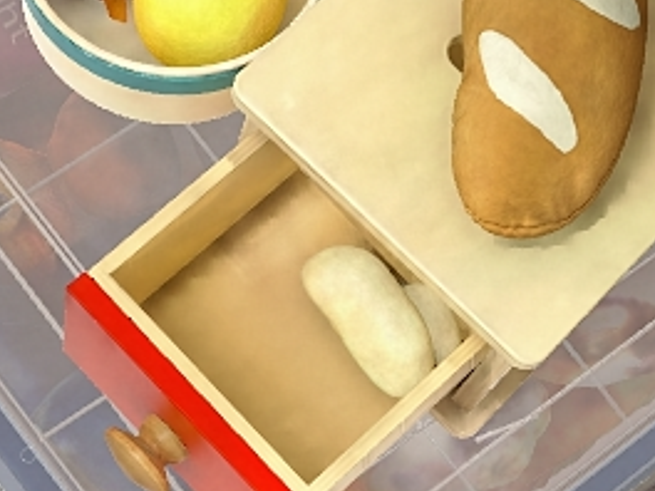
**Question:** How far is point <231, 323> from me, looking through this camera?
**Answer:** 32.4 inches

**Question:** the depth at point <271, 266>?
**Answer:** 32.7 inches

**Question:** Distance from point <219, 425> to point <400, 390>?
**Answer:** 4.0 inches

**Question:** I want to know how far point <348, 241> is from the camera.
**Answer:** 33.0 inches

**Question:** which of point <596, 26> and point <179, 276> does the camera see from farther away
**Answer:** point <179, 276>

